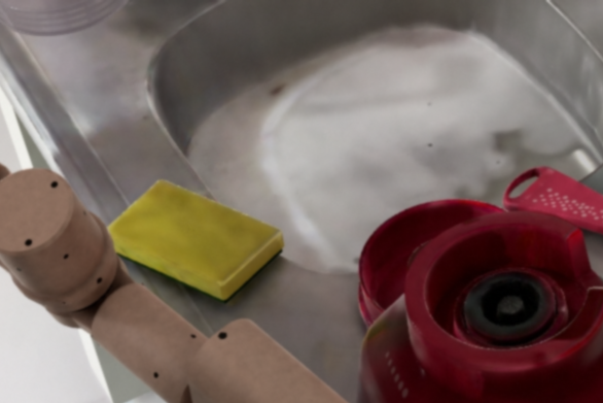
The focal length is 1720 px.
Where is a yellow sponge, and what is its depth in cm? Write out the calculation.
Pixel: (176, 227)
Opposite edges: (126, 209), (262, 271)
Span in the image = √((262 − 126)² + (271 − 209)²) = 149 px
Actual span ≈ 11.2 cm
Depth = focal length × actual span / span in the image = 1720 × 11.2 / 149 = 129.3 cm
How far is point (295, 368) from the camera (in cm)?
97.1
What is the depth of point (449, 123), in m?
1.487
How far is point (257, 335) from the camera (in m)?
0.985
